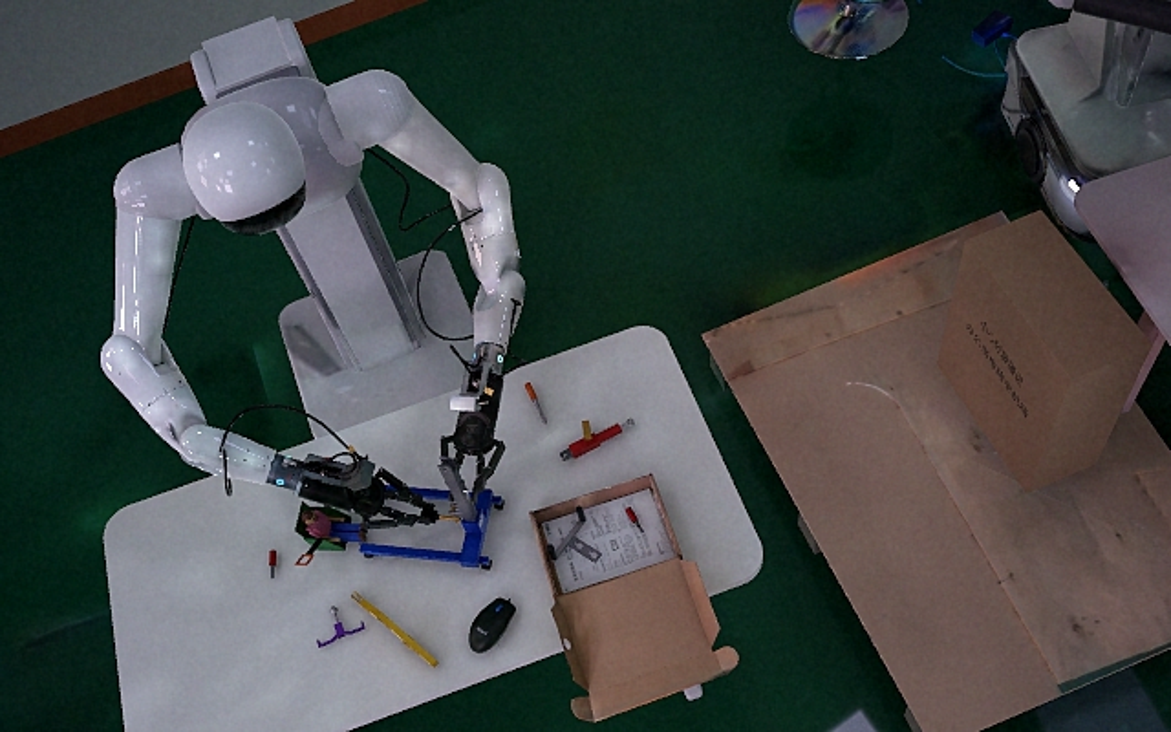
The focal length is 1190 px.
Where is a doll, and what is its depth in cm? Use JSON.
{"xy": [317, 520], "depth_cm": 225.8}
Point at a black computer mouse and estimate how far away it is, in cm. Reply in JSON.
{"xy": [487, 632], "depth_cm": 212.3}
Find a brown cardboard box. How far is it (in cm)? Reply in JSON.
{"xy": [608, 635], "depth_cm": 209.5}
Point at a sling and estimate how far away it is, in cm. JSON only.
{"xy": [335, 513], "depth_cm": 230.0}
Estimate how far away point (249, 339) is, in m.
3.540
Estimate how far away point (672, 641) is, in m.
2.084
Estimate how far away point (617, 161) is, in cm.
372.9
